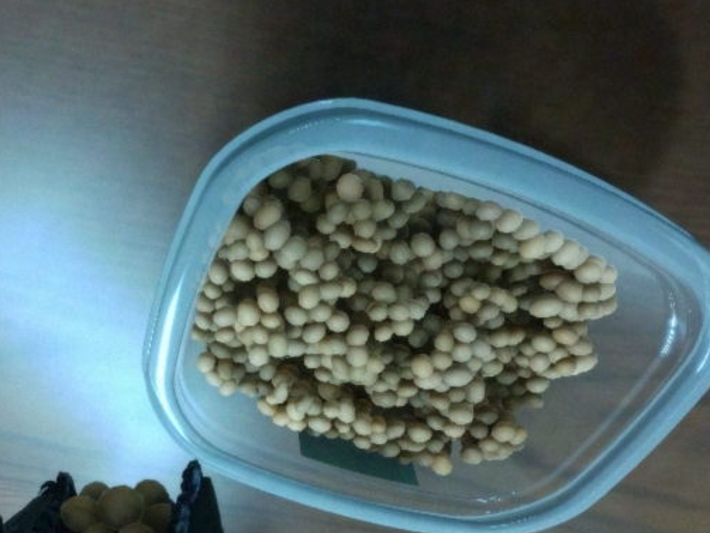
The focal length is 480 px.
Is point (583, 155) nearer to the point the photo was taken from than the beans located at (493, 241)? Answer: no
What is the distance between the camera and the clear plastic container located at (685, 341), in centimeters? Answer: The depth is 17.2 centimeters.
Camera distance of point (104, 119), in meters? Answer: Looks like 0.167 meters.
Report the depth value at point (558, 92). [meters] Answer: Somewhere near 0.212 meters.
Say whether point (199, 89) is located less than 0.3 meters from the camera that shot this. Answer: yes
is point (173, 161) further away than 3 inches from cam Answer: yes
